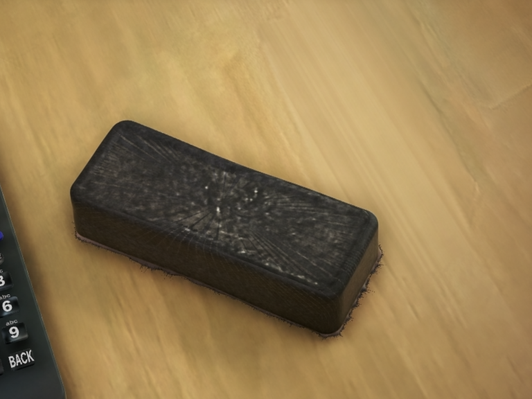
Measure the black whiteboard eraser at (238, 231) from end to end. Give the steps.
Real size ≈ 13.0 cm
Opposite edges: (83, 169), (368, 284)
Size in the image = √((368 − 83)² + (284 − 169)²) = 307 px
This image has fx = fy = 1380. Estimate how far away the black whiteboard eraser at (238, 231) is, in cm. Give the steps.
Distance from the camera = focal length × real size ÷ size in the image = 1380 × 13.0 ÷ 307 = 58.4 cm
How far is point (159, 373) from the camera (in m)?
0.561
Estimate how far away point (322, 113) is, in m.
0.640
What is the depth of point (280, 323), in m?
0.572
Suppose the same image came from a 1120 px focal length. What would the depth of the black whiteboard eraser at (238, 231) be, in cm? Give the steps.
Distance from the camera = focal length × real size ÷ size in the image = 1120 × 13.0 ÷ 307 = 47.4 cm
